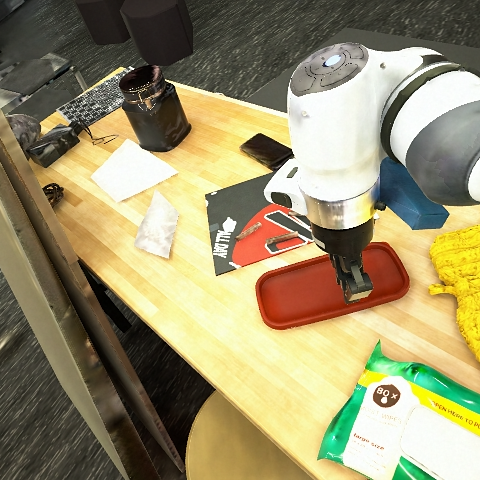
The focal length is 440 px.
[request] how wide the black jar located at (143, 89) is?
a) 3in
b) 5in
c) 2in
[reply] b) 5in
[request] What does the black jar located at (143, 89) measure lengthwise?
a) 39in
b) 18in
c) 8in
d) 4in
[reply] c) 8in
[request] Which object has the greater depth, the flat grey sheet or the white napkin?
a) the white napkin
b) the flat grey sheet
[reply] a) the white napkin
